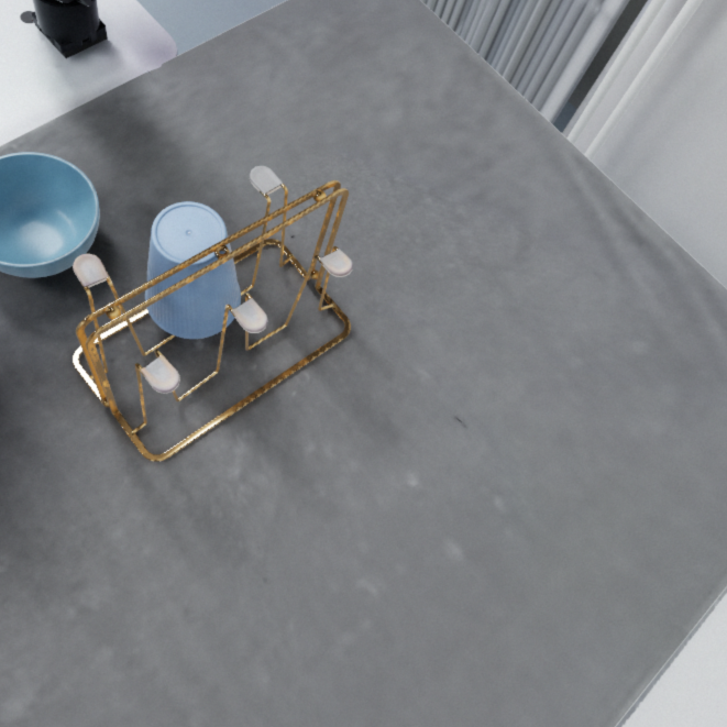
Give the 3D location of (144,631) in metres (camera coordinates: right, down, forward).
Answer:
(-0.175, 0.215, 0.594)

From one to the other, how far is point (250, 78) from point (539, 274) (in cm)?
38.5

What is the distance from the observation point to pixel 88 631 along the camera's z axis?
58.6 centimetres

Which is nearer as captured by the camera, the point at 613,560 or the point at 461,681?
the point at 461,681

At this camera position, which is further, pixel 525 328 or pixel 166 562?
pixel 525 328

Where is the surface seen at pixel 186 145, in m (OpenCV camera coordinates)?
(-0.185, -0.227, 0.781)

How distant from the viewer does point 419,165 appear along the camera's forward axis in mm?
829

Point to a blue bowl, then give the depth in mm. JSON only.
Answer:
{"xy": [7, 212], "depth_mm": 699}

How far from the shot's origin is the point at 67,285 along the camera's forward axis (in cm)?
69.6

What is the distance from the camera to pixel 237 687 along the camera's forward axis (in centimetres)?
59.0

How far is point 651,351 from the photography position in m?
0.791

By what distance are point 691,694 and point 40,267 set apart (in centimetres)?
64.2

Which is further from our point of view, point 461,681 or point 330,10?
point 330,10

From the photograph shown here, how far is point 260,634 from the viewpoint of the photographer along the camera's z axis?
60.9cm

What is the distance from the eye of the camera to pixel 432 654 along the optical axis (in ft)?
2.060

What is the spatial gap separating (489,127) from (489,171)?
0.207ft

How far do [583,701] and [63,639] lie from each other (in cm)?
43.2

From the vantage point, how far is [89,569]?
0.604 m

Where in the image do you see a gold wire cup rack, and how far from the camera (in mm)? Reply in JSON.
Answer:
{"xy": [89, 264], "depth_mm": 551}
